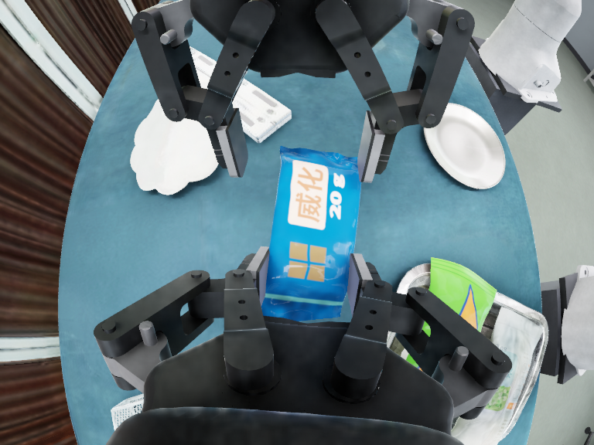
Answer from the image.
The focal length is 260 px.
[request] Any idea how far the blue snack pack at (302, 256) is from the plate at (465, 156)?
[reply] 289 mm
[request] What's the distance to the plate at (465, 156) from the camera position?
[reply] 290 mm
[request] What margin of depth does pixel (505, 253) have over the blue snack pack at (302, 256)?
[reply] 112 mm
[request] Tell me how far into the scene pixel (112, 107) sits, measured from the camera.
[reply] 347 mm
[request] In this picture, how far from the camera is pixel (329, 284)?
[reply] 142 mm
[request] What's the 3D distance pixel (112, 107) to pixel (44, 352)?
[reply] 468 mm
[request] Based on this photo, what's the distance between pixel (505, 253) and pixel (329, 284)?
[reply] 273 mm
